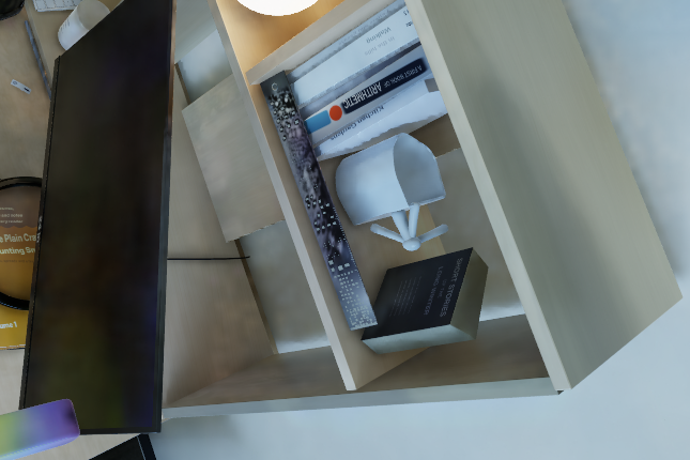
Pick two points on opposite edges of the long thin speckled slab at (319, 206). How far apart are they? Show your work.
Real size ≈ 31.3 cm
Endpoints: (271, 76), (364, 327)
Size in the image = sqrt((364 - 271)^2 + (327 - 76)^2) = 268 px
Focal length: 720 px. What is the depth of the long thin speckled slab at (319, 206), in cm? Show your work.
Distance = focal length * real size / size in the image = 720 * 31.3 / 268 = 84.1 cm
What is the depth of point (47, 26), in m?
1.256
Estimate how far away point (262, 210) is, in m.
1.242
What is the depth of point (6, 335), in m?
1.015
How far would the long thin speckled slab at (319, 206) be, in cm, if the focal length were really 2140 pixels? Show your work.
Distance = focal length * real size / size in the image = 2140 * 31.3 / 268 = 249.9 cm
